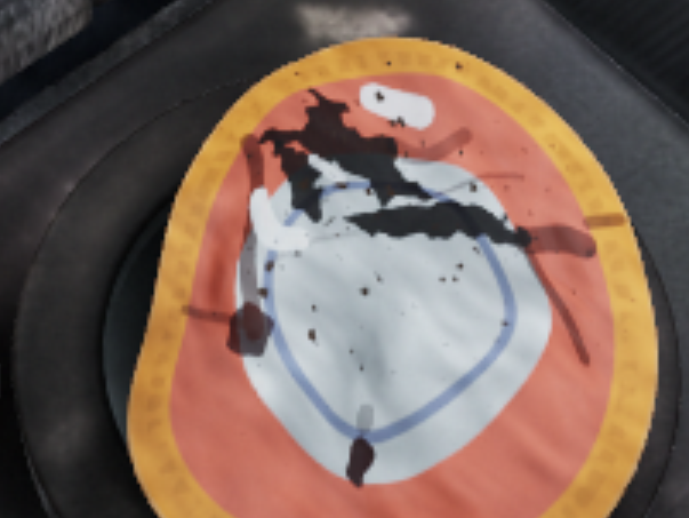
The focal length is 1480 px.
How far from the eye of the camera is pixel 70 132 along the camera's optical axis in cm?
14.7

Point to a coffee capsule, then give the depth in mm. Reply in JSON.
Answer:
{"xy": [488, 303], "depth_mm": 126}

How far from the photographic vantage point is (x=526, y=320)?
126mm

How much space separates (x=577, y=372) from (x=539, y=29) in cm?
4.8

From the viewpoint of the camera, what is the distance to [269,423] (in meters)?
0.117

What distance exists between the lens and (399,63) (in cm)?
13.8

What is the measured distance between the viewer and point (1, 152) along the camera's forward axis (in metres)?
0.145

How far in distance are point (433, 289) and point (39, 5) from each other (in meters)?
0.056

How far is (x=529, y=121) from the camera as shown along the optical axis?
5.36 inches

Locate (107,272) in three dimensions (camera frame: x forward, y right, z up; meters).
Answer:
(0.134, -0.022, -0.001)

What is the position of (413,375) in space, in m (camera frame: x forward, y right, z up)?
(0.120, 0.005, -0.009)

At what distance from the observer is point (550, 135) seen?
13.6 centimetres

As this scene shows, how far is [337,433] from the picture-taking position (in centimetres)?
11.9
